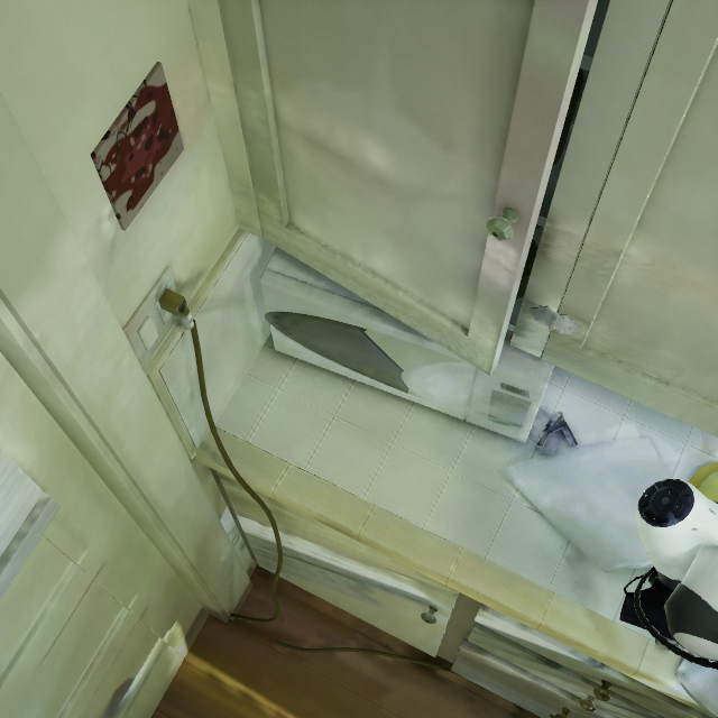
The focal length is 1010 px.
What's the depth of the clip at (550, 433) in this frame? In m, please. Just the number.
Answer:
1.69
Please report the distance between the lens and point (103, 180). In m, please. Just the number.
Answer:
1.05
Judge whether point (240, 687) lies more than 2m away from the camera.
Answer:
Yep.
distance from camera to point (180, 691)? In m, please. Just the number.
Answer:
2.41
